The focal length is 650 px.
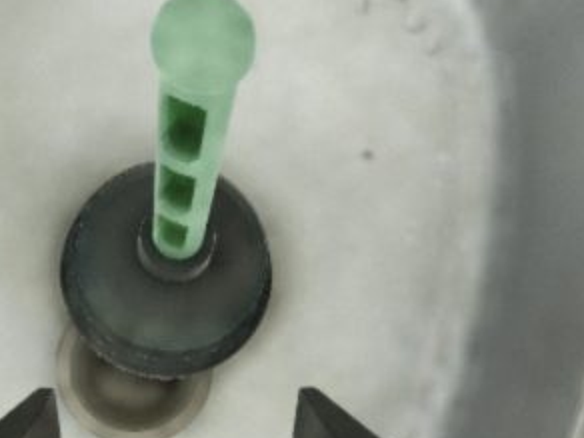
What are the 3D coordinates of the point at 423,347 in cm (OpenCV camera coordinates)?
(6.4, 6.1, 30.3)

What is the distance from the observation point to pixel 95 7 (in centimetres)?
29.0

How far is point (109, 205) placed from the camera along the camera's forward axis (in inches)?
9.62

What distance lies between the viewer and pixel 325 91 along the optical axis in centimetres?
30.9

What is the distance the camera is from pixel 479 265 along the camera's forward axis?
30.2 centimetres

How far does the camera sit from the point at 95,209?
24.6 centimetres

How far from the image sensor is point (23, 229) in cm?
28.0

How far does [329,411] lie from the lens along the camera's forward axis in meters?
0.100

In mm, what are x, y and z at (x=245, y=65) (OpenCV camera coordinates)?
(-9, -30, 125)

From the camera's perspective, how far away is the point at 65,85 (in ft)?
0.940

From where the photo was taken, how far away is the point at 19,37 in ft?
0.919

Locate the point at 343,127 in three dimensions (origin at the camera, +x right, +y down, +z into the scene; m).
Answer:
(0.025, -0.044, 0.310)
